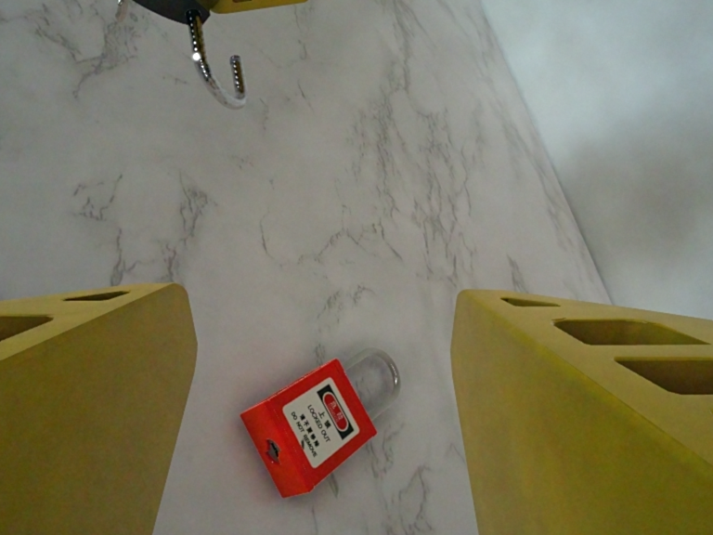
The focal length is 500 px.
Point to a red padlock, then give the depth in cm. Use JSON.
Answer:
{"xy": [296, 446], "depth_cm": 19.5}

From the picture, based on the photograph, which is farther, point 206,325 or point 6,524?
point 206,325

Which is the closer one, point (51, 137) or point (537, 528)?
point (537, 528)

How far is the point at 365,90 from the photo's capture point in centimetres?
38.7

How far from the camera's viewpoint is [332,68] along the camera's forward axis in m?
0.371

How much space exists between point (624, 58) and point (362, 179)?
0.377 metres

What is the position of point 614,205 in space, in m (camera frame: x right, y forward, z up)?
(0.269, 0.521, 0.065)

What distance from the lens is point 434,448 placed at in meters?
0.269

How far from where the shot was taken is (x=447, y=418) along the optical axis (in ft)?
0.938

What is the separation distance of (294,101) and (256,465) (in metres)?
0.224

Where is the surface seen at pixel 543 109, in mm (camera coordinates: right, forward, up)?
(223, 594, 188)

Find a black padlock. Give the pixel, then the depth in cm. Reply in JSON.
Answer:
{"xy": [199, 15], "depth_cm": 17.3}

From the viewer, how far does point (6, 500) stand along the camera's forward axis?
0.037 metres

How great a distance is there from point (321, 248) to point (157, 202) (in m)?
0.091

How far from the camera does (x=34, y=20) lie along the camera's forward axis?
0.228 metres

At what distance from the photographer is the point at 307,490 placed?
190 millimetres

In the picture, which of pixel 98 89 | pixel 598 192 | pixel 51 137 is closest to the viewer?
pixel 51 137

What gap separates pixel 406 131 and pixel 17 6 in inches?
10.24

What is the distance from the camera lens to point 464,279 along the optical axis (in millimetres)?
360
